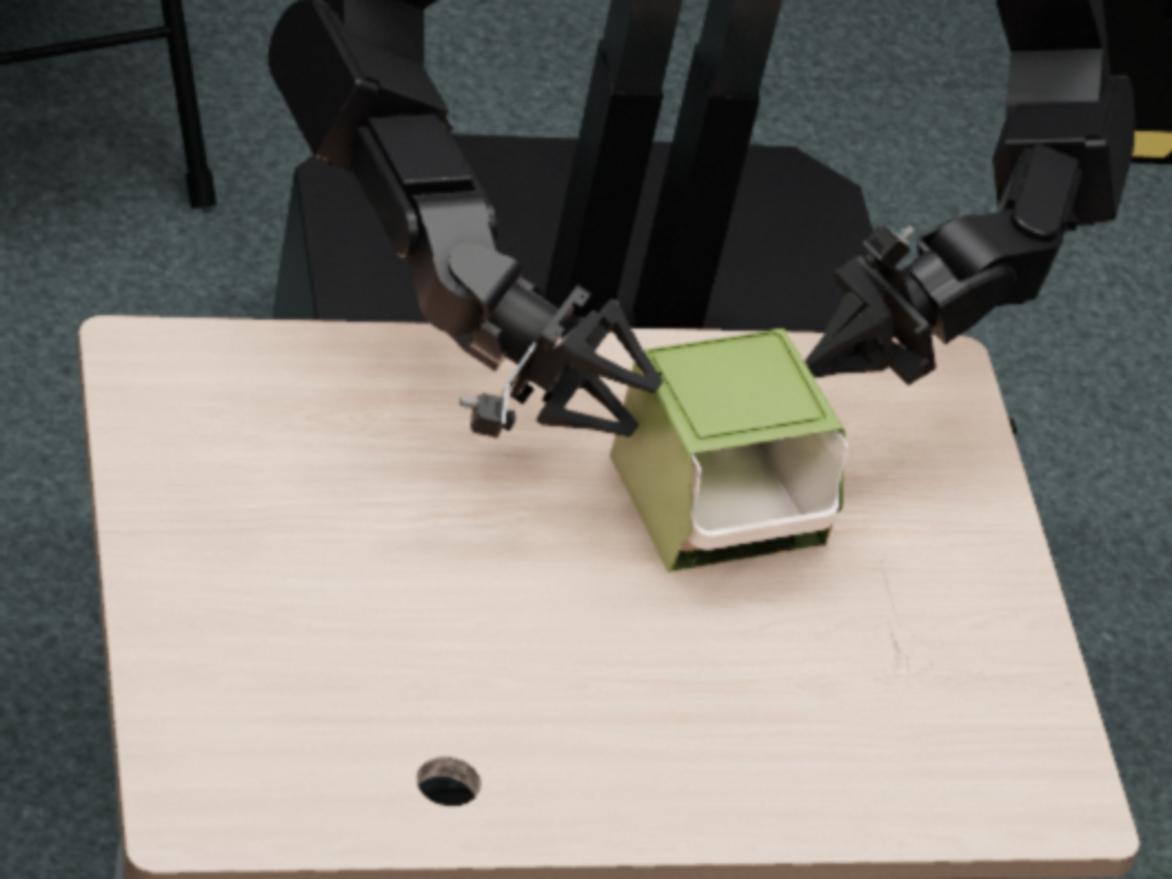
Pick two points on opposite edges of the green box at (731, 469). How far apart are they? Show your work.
True size ≈ 18.4 cm
Edges: (709, 339), (747, 557)
Apparent size = √((747 − 709)² + (557 − 339)²) = 221 px
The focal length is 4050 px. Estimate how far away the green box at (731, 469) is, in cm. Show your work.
Distance from the camera = focal length × true size ÷ apparent size = 4050 × 18.4 ÷ 221 = 337.2 cm
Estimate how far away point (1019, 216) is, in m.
3.446
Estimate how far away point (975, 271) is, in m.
3.401
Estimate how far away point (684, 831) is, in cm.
313.9
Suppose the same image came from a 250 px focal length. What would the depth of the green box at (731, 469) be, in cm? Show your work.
Distance from the camera = focal length × true size ÷ apparent size = 250 × 18.4 ÷ 221 = 20.8 cm
